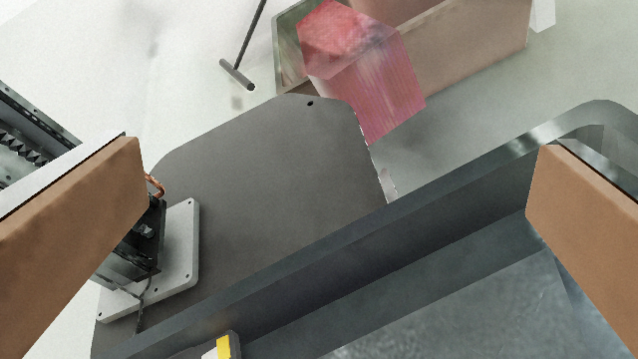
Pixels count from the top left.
How far back from the lens is point (487, 33)?
1006 mm

If I'm looking through this camera, how far away is point (277, 202)?
703 mm

Distance of point (454, 184) from the lens?
229 mm

Less than 100 mm between the lens and point (560, 356)? Answer yes or no.
no

Estimate depth: point (63, 201).
60 mm

I need to know which of point (483, 265) and point (166, 260) is farther from the camera.
point (166, 260)

